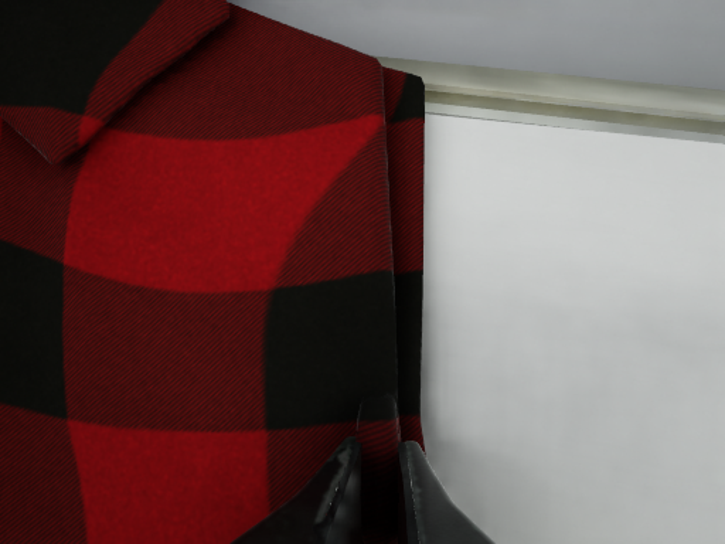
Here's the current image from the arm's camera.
The photo places pixel column 586, row 527 at a depth of 0.152 m.
The camera depth at pixel column 534, row 380 is 0.159 m.
Going straight from pixel column 340, row 252 to pixel column 313, row 539 covers 0.080 m.
Pixel column 337, row 346 is at a depth of 0.146 m.
